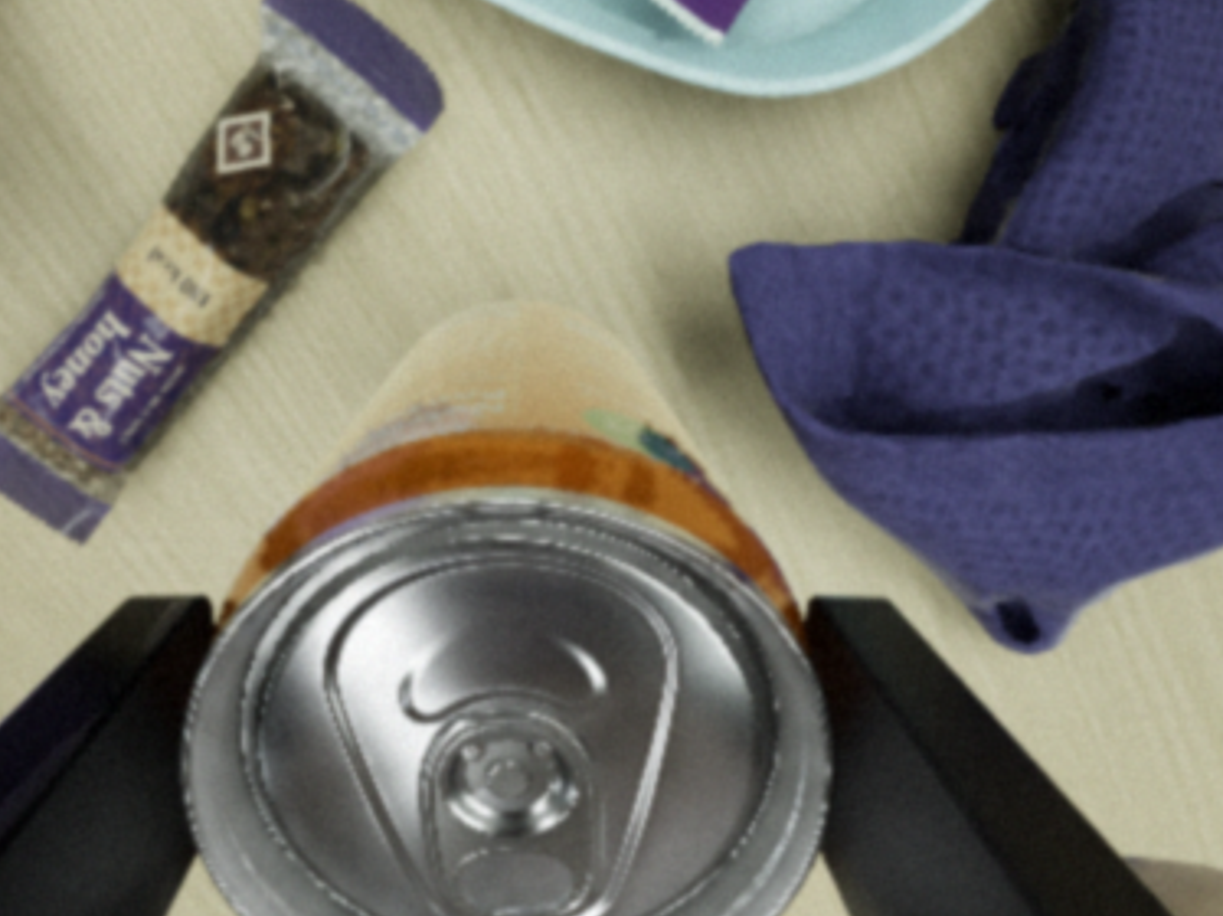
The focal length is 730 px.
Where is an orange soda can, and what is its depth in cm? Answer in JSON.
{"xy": [465, 636], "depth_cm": 5.9}
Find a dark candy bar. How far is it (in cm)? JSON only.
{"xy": [103, 374], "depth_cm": 18.1}
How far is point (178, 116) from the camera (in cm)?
18.4
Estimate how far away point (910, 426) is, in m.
0.163
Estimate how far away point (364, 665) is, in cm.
6.0
